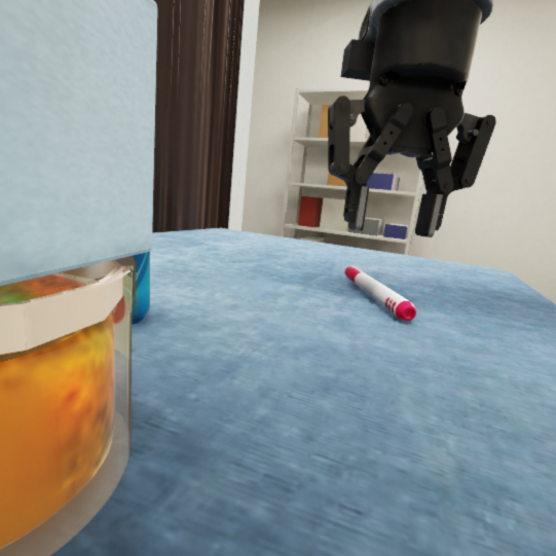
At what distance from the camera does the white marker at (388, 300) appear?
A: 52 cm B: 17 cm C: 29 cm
C
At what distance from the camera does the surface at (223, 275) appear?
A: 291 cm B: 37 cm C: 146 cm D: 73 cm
B
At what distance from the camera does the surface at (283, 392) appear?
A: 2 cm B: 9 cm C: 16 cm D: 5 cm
C
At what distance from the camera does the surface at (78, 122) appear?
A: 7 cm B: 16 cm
A
